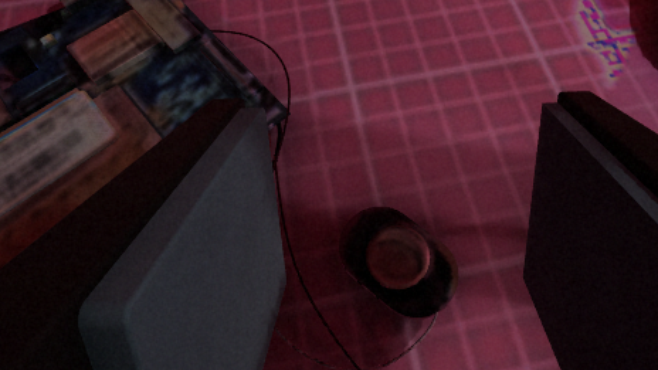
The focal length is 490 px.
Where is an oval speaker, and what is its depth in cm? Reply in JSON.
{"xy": [431, 281], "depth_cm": 9.4}
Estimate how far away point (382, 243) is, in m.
0.096
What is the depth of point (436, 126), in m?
0.116
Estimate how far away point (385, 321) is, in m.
0.094
